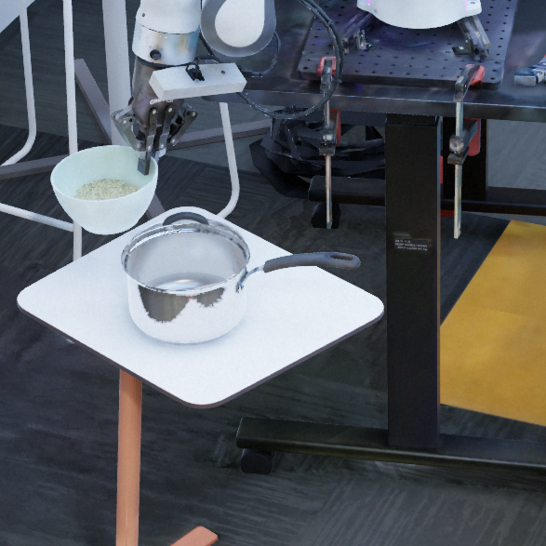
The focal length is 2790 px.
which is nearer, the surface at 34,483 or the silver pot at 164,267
Depth-wise, of the surface at 34,483 and the silver pot at 164,267, the nearer is the silver pot at 164,267.
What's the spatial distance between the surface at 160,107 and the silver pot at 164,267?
A string stretched from the surface at 160,107 to the silver pot at 164,267 would measure 0.22 metres.
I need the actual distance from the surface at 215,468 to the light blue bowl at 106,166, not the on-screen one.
The direct distance between the surface at 215,468 and the light blue bowl at 106,166 works out to 0.81 metres.
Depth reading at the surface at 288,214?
From where the picture was taken, the surface at 288,214 is about 5.27 metres away.
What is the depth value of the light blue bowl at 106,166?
The distance from the camera to the light blue bowl at 106,166 is 3.96 metres.
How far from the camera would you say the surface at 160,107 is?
In camera coordinates, the surface at 160,107 has a depth of 3.88 metres.
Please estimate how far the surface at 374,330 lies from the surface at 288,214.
distance from the surface at 374,330 to the surface at 288,214 is roughly 0.43 metres
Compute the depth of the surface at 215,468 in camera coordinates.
Relative to the camera, the surface at 215,468 sits at a depth of 4.60 metres.
